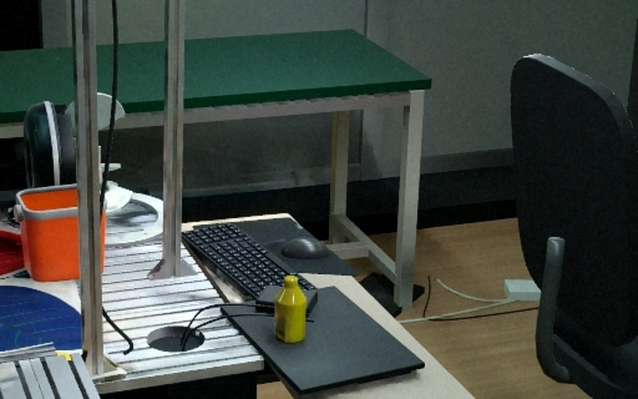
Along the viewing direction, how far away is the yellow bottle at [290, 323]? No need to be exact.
233 cm

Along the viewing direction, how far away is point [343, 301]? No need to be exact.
252 cm

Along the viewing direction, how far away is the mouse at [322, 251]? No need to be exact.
276 cm

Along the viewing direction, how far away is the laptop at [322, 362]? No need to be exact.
229 cm

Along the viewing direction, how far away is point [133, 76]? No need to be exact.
391 cm

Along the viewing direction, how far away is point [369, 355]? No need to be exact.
232 cm

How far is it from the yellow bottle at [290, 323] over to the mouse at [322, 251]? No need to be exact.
44 cm

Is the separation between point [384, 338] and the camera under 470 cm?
yep

